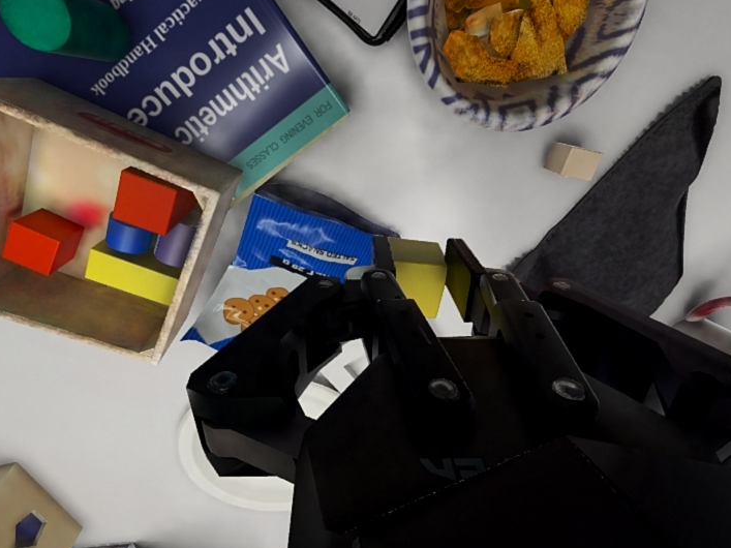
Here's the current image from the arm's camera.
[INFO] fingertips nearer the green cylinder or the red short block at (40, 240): The green cylinder
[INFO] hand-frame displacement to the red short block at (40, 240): 0.227 m to the left / 0.018 m down / 0.068 m forward
